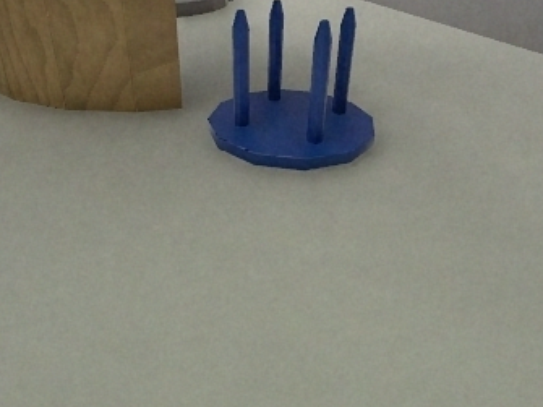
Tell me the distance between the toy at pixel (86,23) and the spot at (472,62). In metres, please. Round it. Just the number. 0.19
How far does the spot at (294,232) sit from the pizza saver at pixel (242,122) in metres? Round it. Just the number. 0.05
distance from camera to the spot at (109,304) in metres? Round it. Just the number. 0.08
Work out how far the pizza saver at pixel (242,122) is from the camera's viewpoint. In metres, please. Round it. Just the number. 0.12
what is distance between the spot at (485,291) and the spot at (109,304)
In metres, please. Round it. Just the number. 0.07
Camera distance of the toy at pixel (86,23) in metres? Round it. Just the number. 0.12
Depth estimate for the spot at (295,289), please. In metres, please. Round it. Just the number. 0.08
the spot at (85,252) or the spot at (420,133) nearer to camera spot at (85,252)
